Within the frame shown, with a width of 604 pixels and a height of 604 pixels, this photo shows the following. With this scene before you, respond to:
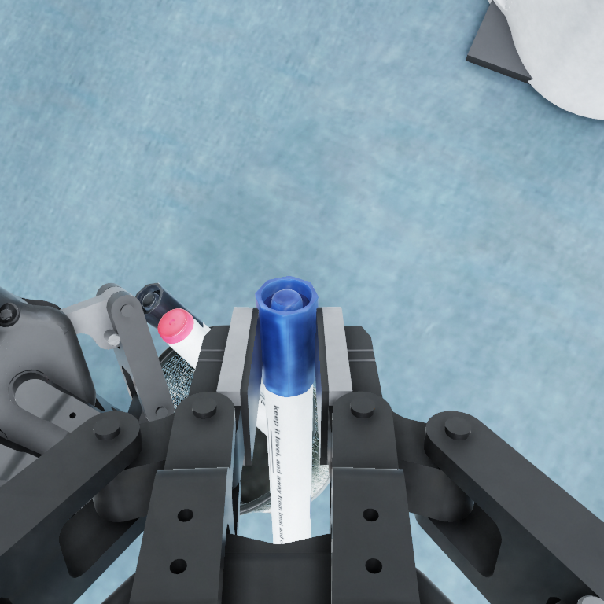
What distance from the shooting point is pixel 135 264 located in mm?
463

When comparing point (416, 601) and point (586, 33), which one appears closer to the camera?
point (416, 601)

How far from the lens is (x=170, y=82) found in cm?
47.9

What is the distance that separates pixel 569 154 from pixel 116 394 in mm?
371

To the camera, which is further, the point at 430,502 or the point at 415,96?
the point at 415,96

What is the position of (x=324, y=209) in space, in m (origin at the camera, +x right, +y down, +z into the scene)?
(0.017, -0.068, 0.455)

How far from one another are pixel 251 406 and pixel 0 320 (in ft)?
0.417

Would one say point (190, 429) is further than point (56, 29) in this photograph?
No

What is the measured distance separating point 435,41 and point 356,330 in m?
0.378

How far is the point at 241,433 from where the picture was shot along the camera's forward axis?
13.5 centimetres

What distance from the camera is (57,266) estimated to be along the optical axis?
0.468m

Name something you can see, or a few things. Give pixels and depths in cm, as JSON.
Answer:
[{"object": "blue-capped marker", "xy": [285, 495], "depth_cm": 20.5}]

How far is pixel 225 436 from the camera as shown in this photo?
4.66 inches

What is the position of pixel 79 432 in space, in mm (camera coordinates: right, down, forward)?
(-43, 25, 119)

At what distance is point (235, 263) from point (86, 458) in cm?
34.7

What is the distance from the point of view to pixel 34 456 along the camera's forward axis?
0.756 feet

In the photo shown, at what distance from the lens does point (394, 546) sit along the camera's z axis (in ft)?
0.300

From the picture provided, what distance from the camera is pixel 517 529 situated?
0.335 ft
